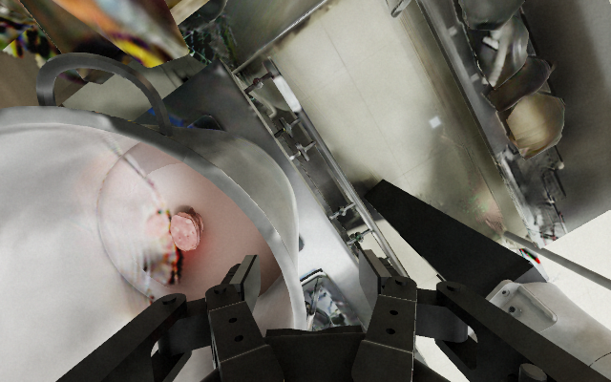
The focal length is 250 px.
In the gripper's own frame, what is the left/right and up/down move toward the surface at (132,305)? 0.291 m to the left and 0.183 m down to line up with the surface at (132,305).
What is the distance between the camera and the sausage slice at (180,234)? Depth: 0.399 m.
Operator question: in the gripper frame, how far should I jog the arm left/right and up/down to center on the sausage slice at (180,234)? In gripper coordinates, pointing the fingers straight at the sausage slice at (180,234) calls for a shift of 0.195 m to the left and 0.056 m down.
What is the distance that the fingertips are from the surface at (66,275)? The surface at (66,275) is 0.412 m away.
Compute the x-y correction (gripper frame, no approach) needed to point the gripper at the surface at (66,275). To line the gripper up with the surface at (66,275) in its own frame, it should move 0.342 m to the left and 0.103 m down.
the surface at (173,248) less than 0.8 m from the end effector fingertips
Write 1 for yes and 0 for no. 1
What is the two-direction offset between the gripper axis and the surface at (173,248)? The alignment correction needed for the surface at (173,248) in the tool frame is 0.225 m to the left and 0.091 m down.
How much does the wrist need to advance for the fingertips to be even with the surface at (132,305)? Something like 0.259 m.
